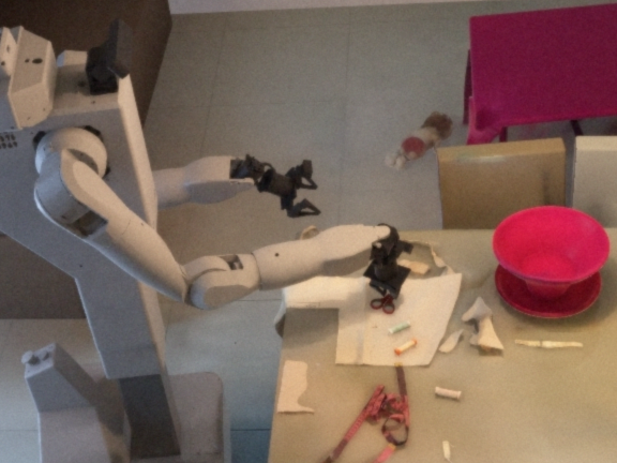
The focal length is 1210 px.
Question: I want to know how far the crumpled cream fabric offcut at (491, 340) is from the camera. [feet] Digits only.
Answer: 9.5

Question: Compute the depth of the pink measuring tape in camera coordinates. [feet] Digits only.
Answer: 9.1

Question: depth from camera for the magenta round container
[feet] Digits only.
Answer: 10.0

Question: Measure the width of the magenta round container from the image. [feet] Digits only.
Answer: 0.8

